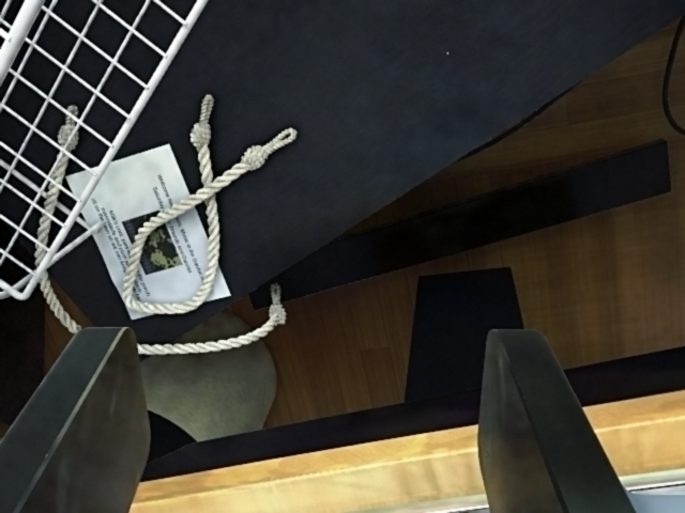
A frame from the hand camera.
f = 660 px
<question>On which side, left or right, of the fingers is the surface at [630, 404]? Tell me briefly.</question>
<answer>Right, judging by the image.</answer>
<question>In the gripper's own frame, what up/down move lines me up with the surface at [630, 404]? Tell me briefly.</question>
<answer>It's 0.212 m down in the gripper's frame.</answer>
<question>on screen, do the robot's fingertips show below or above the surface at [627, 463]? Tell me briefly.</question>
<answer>In the image, the robot's fingertips are above the surface at [627, 463].</answer>
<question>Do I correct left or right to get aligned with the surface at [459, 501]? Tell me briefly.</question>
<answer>Right, as far as I can tell.</answer>
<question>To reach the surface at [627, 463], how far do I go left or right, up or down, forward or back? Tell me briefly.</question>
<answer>I'd say 0.185 m right, 0.241 m down and 0.246 m forward.</answer>
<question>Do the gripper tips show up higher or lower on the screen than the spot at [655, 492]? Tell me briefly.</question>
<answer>The gripper tips are higher in the photo.</answer>
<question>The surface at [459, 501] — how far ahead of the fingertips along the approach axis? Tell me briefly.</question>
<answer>Looks like 0.254 m.</answer>
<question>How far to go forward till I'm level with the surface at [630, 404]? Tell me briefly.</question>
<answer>Roughly 0.268 m.</answer>
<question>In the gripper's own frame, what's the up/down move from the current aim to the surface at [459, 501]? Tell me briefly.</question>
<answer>The surface at [459, 501] is 0.283 m down.</answer>
